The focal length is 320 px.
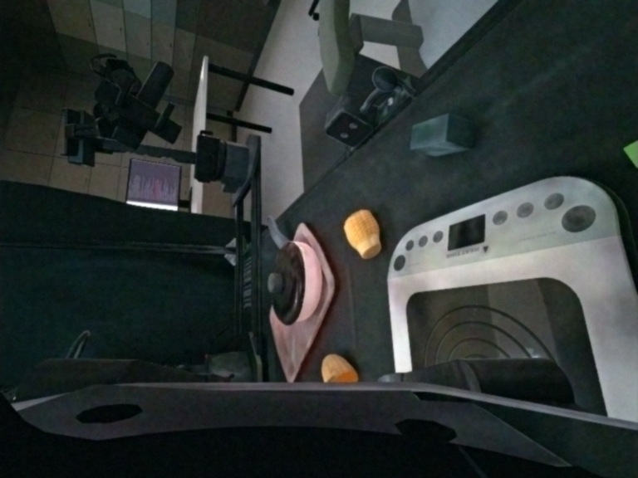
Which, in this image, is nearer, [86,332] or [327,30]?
[86,332]

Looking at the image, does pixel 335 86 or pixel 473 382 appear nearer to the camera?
pixel 473 382

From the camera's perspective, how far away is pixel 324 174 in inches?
18.02

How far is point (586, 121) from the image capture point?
174mm

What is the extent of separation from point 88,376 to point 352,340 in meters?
0.318

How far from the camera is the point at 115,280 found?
0.729m

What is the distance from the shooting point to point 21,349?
645 mm

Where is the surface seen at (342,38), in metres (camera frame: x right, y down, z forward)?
(0.047, -0.402, 0.632)

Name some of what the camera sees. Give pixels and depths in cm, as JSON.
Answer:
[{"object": "cookware", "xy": [294, 274], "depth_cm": 40.9}, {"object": "pink frying pan", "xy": [315, 274], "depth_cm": 40.6}, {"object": "dark green block", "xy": [449, 139], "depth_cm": 22.6}]

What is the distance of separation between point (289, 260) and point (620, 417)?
344 millimetres

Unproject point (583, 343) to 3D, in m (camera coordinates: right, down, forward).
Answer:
(0.118, 0.047, 0.140)

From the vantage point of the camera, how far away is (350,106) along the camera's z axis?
0.328m

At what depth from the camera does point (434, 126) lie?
0.767 ft

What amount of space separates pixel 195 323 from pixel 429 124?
30.25 inches

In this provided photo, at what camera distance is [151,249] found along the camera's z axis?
0.759m

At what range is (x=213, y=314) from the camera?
2.776 feet

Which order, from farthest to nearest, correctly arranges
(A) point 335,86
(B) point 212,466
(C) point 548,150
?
(A) point 335,86 > (C) point 548,150 > (B) point 212,466

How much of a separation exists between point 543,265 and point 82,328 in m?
0.850
